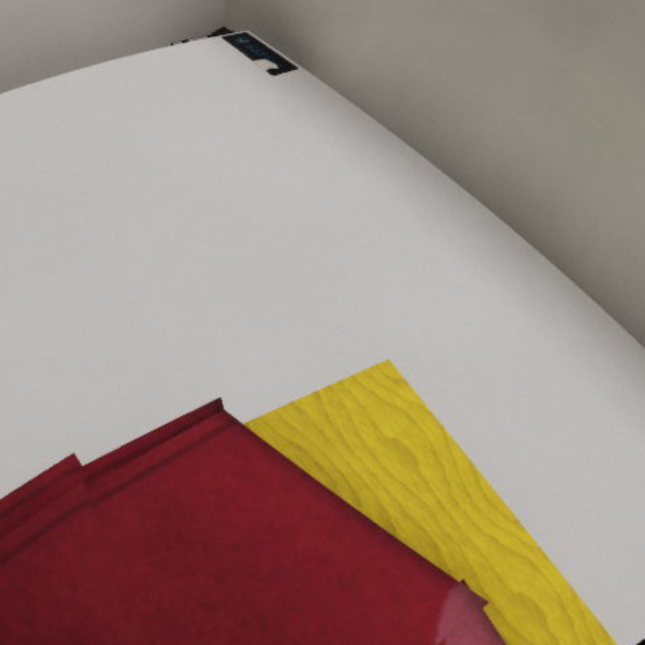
Prompt: What is the distance between the camera and the point at column 634, row 325?
A) 210 mm
B) 362 mm
Response: B

Prompt: Please report the distance between the lens and the point at column 519, row 612.
A) 103 mm
B) 159 mm
Response: B

Prompt: I want to know how far the point at column 450, row 248 is from the camera.
A) 208 mm
B) 399 mm
Response: B

Prompt: Say the depth of the point at column 408, row 143.
A) 482 mm
B) 324 mm
Response: A

